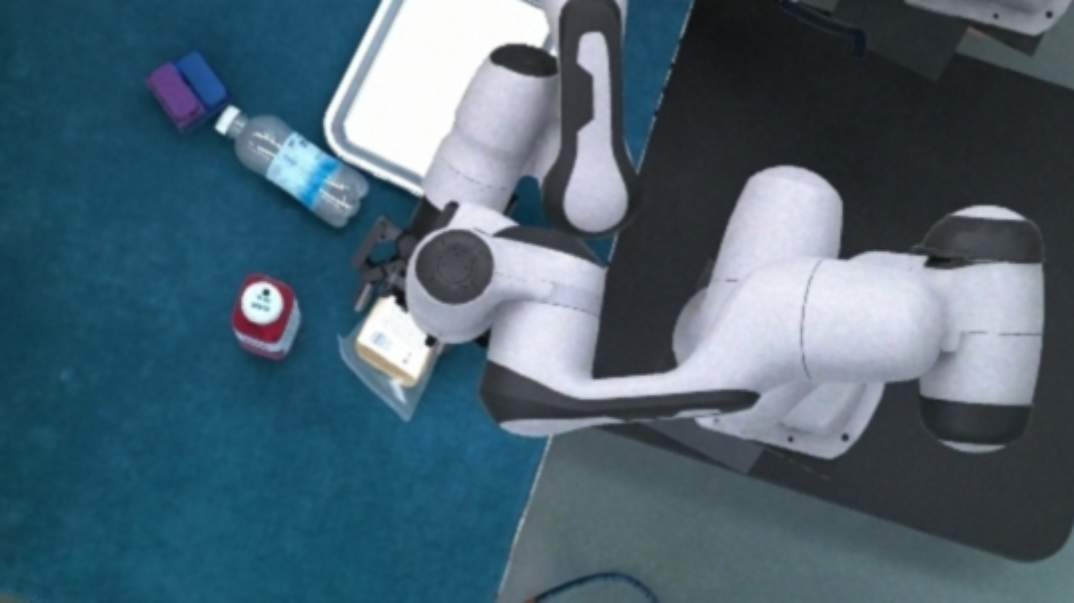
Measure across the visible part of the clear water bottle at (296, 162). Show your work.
Physical size: about 5.5 cm
Edge pixels: (281, 186), (310, 141)
Size in the image = sqrt((310 - 281)^2 + (186 - 141)^2) = 54 px
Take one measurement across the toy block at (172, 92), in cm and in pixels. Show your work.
Physical size: about 6.6 cm
Edge pixels: (156, 69), (193, 121)
Size in the image = sqrt((193 - 156)^2 + (121 - 69)^2) = 64 px
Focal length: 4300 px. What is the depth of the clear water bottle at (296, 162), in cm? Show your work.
Distance = focal length * physical size / size in the image = 4300 * 5.5 / 54 = 438.0 cm
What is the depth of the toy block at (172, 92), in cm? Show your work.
Distance = focal length * physical size / size in the image = 4300 * 6.6 / 64 = 443.4 cm
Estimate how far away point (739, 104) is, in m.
5.13
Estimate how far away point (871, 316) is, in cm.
376.5
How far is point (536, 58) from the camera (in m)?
4.28
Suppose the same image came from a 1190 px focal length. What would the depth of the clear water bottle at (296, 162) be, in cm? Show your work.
Distance = focal length * physical size / size in the image = 1190 * 5.5 / 54 = 121.2 cm
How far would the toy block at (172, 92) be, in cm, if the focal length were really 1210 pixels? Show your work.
Distance = focal length * physical size / size in the image = 1210 * 6.6 / 64 = 124.8 cm
